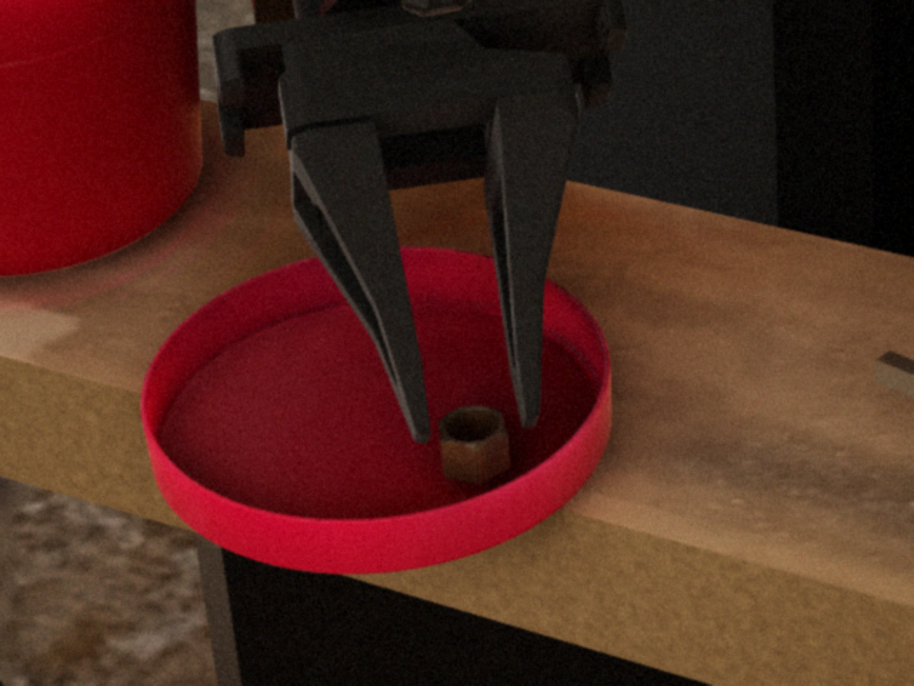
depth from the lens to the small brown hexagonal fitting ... 839 millimetres.
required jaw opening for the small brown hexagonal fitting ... 17 millimetres.
